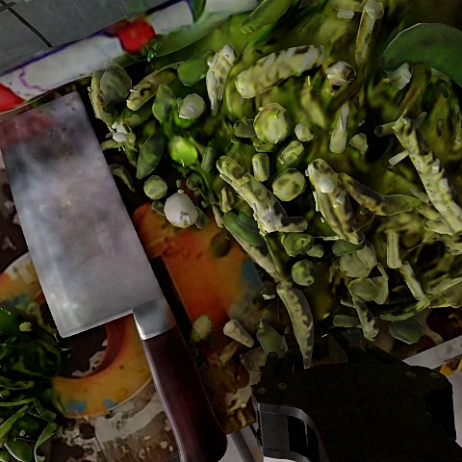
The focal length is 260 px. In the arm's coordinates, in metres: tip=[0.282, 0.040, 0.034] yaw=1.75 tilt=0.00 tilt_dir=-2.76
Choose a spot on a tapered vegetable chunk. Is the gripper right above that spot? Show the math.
Tapered vegetable chunk: pixel (234, 325)
Going straight down, the gripper lands at: (307, 335)
Gap right in the picture ≈ -0.056 m
Gap up in the picture ≈ 0.011 m
Picture right, in the arm's axes = (cos(yaw), sin(yaw)) = (cos(1.75), sin(1.75)) = (-0.178, 0.984)
Picture up, in the arm's axes = (-sin(yaw), cos(yaw)) = (-0.984, -0.178)
Move = gap right * picture right + gap up * picture up = -0.056 * (-0.178, 0.984) + 0.011 * (-0.984, -0.178) = (-0.001, -0.057) m
Target = tip + move = (0.282, 0.040) + (-0.001, -0.057) = (0.281, -0.017) m
Length of the move = sqrt((-0.001)^2 + (-0.057)^2) = 0.057 m
Lined up (within 0.02 m)? 0.057 >= 0.02, so no
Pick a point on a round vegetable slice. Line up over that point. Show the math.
Round vegetable slice: pixel (188, 214)
Going straight down, the gripper lands at: (307, 335)
Gap right in the picture ≈ -0.082 m
Gap up in the picture ≈ 0.101 m
Picture right, in the arm's axes = (cos(yaw), sin(yaw)) = (cos(1.75), sin(1.75)) = (-0.178, 0.984)
Picture up, in the arm's axes = (-sin(yaw), cos(yaw)) = (-0.984, -0.178)
Move = gap right * picture right + gap up * picture up = -0.082 * (-0.178, 0.984) + 0.101 * (-0.984, -0.178) = (-0.085, -0.099) m
Target = tip + move = (0.282, 0.040) + (-0.085, -0.099) = (0.197, -0.059) m
Length of the move = sqrt((-0.085)^2 + (-0.099)^2) = 0.130 m
Already lined up (within 0.02 m)? 0.130 >= 0.02, so no
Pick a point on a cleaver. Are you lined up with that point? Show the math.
Cleaver: pixel (54, 142)
Going straight down, the gripper lands at: (307, 335)
Gap right in the picture ≈ -0.186 m
Gap up in the picture ≈ 0.168 m
Picture right, in the arm's axes = (cos(yaw), sin(yaw)) = (cos(1.75), sin(1.75)) = (-0.178, 0.984)
Picture up, in the arm's axes = (-sin(yaw), cos(yaw)) = (-0.984, -0.178)
Move = gap right * picture right + gap up * picture up = -0.186 * (-0.178, 0.984) + 0.168 * (-0.984, -0.178) = (-0.132, -0.213) m
Target = tip + move = (0.282, 0.040) + (-0.132, -0.213) = (0.150, -0.173) m
Length of the move = sqrt((-0.132)^2 + (-0.213)^2) = 0.251 m
Lined up (within 0.02 m)? 0.251 >= 0.02, so no
